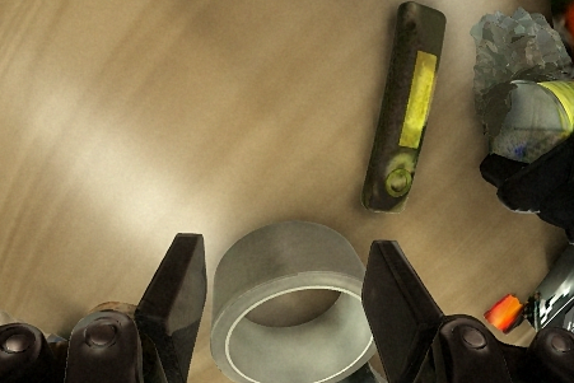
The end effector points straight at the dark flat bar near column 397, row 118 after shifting 57 mm to the right and 31 mm up.
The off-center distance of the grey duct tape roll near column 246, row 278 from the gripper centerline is 15 mm to the left.
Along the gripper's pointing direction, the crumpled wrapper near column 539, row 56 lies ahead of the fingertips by 64 mm.
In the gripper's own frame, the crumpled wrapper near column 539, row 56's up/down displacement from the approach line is 76 mm up.
